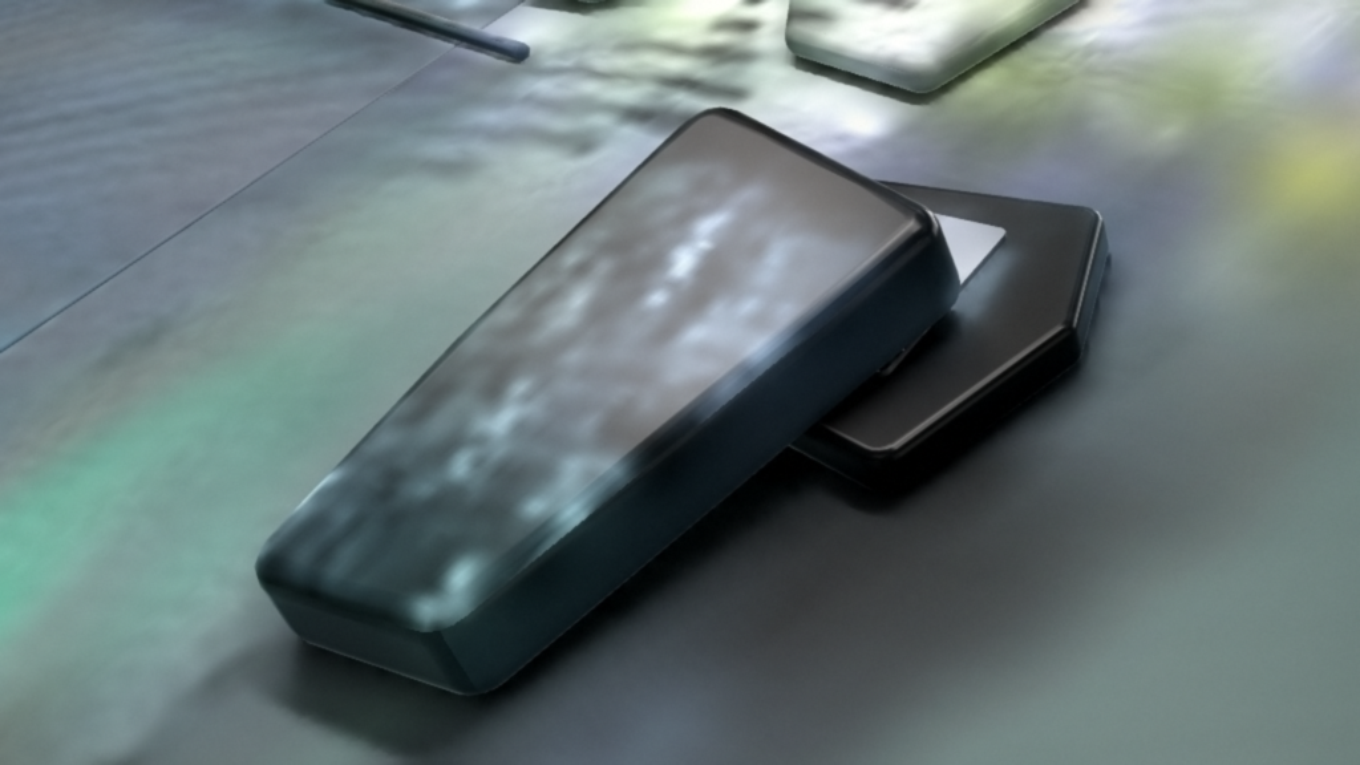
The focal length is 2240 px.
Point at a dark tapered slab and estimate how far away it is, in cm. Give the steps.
Position in the image: (639, 318)
Edges: (307, 642), (865, 175)
Apparent size = sqrt((865 - 307)^2 + (642 - 175)^2) = 728 px
True size: about 19.7 cm
Distance = focal length * true size / apparent size = 2240 * 19.7 / 728 = 60.6 cm
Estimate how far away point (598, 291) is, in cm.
62.6
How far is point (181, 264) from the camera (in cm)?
80.0
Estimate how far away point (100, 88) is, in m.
0.943
